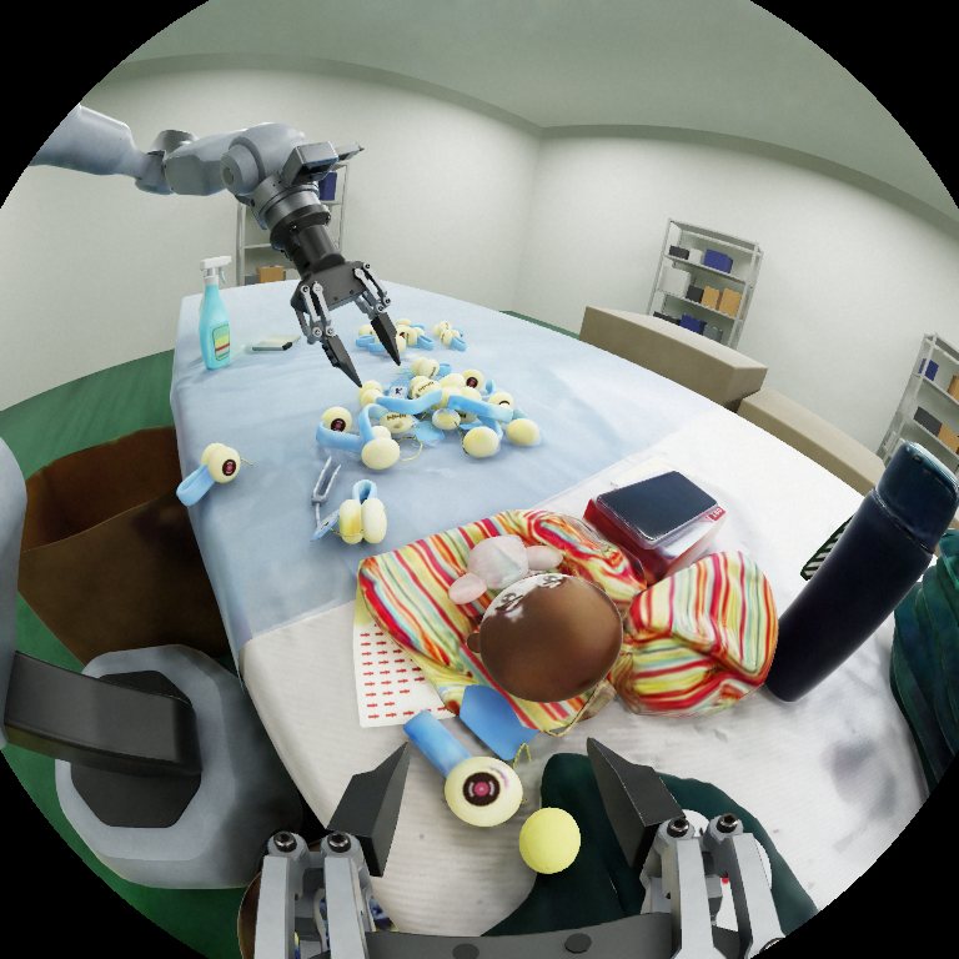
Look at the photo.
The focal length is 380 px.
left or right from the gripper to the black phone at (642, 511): right
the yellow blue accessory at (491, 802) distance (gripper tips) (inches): 2.8
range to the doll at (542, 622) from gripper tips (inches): 4.2
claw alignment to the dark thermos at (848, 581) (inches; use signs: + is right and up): 10.8, 1.2
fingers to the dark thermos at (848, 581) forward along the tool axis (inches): 2.4
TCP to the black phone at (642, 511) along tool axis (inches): 8.4
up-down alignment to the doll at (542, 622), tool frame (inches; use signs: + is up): 0.8
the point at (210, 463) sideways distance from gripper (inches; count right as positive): -12.4
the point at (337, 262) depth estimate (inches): 12.9
